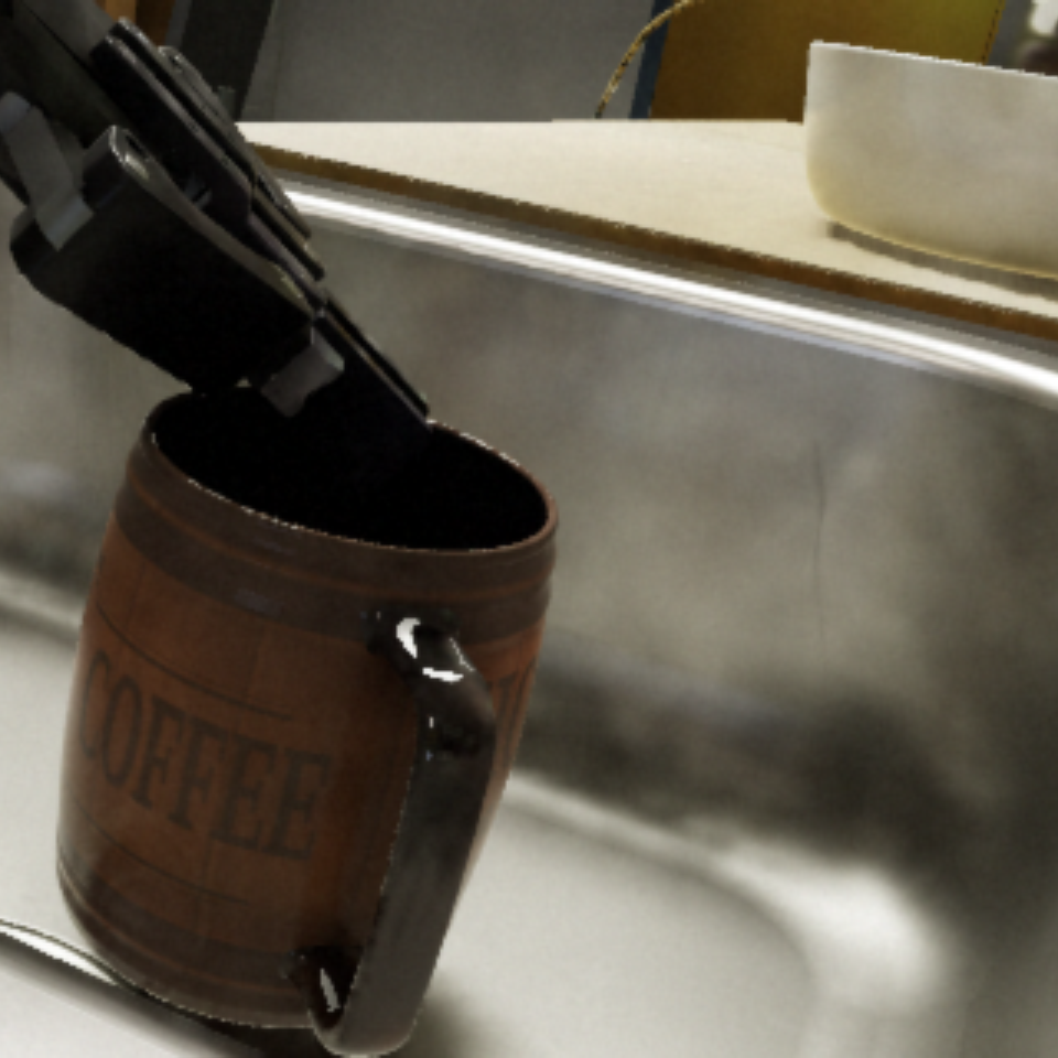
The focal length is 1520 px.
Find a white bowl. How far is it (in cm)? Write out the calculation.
Location: (947, 160)
Endpoints: (976, 264), (1007, 69)
Apparent span = √((1007 − 976)² + (264 − 69)²) = 197 px
Actual span ≈ 6.9 cm
Depth = focal length × actual span ÷ apparent span = 1520 × 6.9 ÷ 197 = 53.2 cm
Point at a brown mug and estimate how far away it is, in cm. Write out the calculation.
Location: (259, 874)
Endpoints: (72, 659), (512, 769)
Apparent span = √((512 − 72)² + (769 − 659)²) = 454 px
Actual span ≈ 8.9 cm
Depth = focal length × actual span ÷ apparent span = 1520 × 8.9 ÷ 454 = 29.8 cm
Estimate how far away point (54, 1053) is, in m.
0.093
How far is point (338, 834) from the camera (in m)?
0.282
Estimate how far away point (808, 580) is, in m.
0.422
